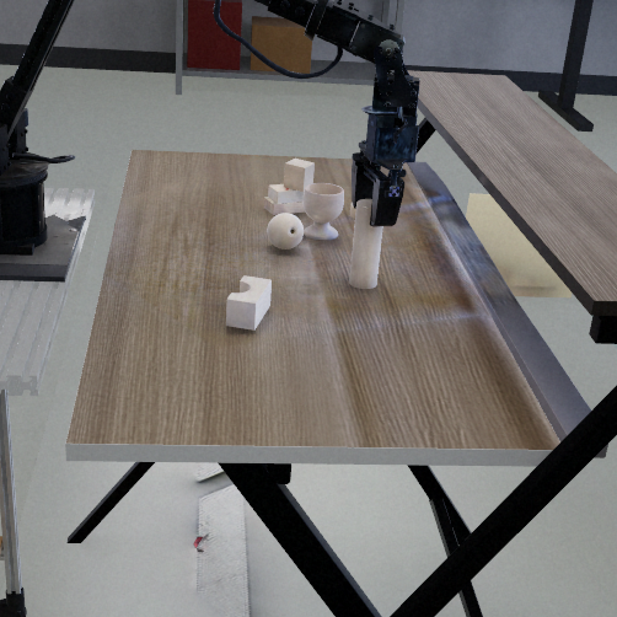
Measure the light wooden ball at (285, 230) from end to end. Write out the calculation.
Actual size ≈ 4.1 cm
Edges: (272, 243), (298, 218)
Apparent size = sqrt((298 - 272)^2 + (243 - 218)^2) = 36 px
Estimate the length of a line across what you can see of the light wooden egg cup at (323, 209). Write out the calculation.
Actual size ≈ 7.2 cm
Edges: (323, 183), (323, 240)
Apparent size = 240 - 183 = 57 px
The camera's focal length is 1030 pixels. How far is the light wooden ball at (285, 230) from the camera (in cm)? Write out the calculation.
Depth = focal length * actual size / apparent size = 1030 * 4.1 / 36 = 117.3 cm
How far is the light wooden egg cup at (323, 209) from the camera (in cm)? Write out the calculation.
Depth = focal length * actual size / apparent size = 1030 * 7.2 / 57 = 130.1 cm
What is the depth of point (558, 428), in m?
0.86
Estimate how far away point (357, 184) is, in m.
1.09
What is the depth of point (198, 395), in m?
0.88
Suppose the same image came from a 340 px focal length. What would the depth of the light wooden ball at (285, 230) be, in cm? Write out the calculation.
Depth = focal length * actual size / apparent size = 340 * 4.1 / 36 = 38.7 cm
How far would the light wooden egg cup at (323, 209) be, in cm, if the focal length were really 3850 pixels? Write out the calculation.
Depth = focal length * actual size / apparent size = 3850 * 7.2 / 57 = 486.3 cm
